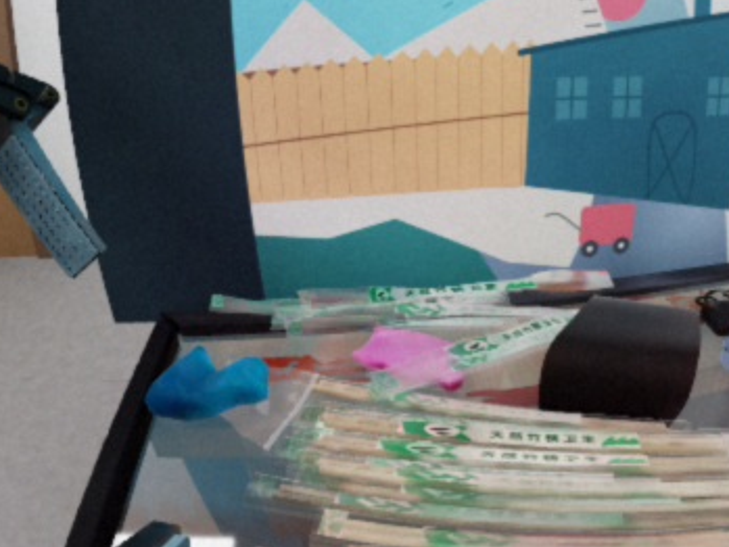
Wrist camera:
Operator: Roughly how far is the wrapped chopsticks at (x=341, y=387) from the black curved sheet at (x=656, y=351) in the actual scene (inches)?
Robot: Around 6.6 inches, point to point.
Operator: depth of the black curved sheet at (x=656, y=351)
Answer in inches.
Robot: Looks like 10.6 inches.
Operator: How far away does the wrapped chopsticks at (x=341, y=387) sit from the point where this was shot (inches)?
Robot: 12.8 inches from the camera.
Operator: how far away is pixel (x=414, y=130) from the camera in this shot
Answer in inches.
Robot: Looks like 14.0 inches.
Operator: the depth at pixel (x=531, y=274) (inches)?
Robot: Close to 15.9 inches.
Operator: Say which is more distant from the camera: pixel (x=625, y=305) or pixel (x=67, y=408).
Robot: Pixel (x=67, y=408) is the more distant one.
